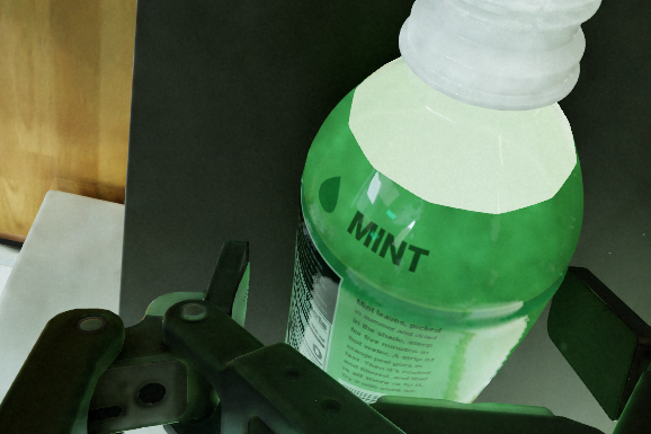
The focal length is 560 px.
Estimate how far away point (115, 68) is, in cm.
71.1
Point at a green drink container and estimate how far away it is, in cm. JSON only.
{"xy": [481, 200], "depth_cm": 10.1}
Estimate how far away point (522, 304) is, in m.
0.113
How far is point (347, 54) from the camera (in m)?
0.145
